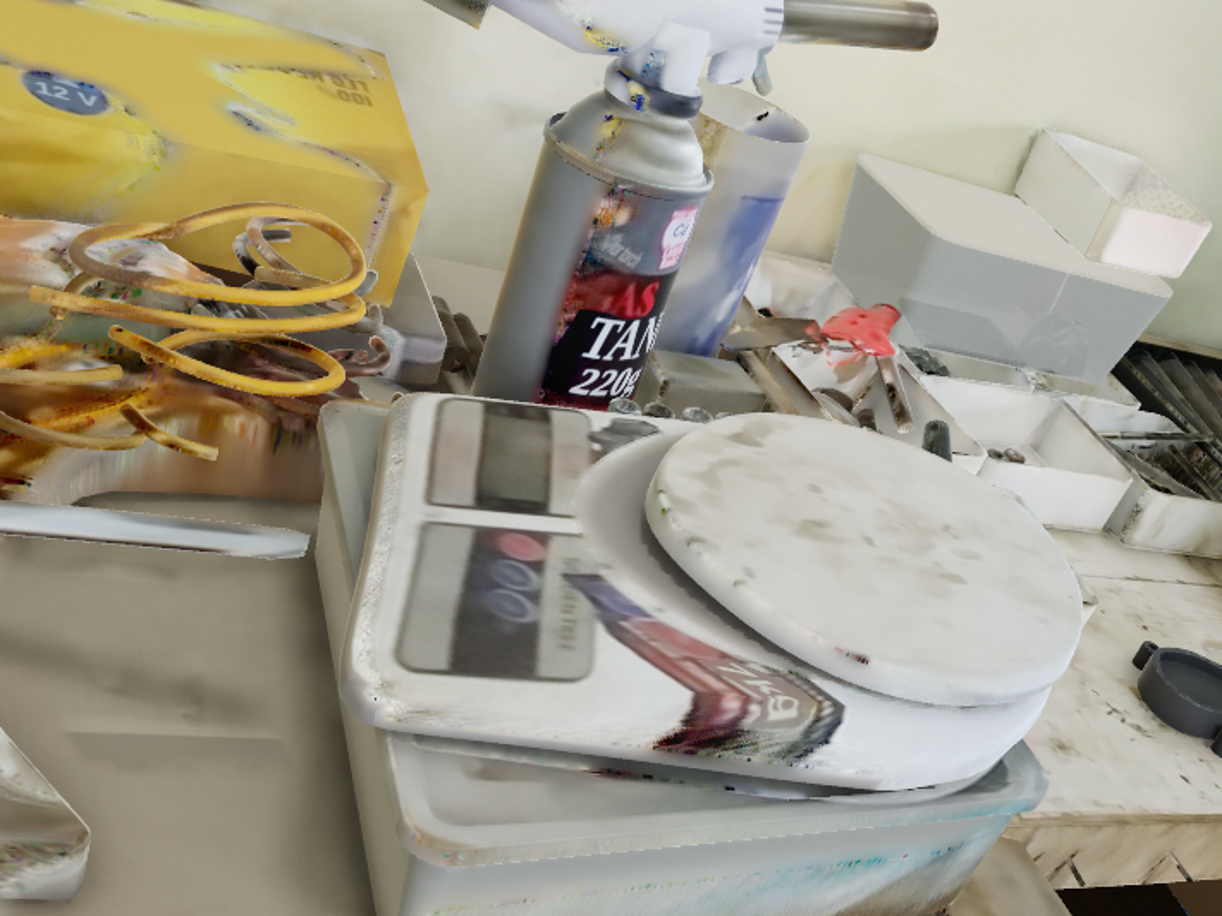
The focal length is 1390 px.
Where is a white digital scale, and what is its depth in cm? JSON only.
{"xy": [760, 561], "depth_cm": 44.2}
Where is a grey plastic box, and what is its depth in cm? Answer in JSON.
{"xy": [894, 246], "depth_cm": 82.0}
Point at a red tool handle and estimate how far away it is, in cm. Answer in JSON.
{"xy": [872, 322], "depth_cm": 79.7}
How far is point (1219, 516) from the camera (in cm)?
82.0
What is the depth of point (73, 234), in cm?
55.0
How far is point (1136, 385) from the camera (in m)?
0.958
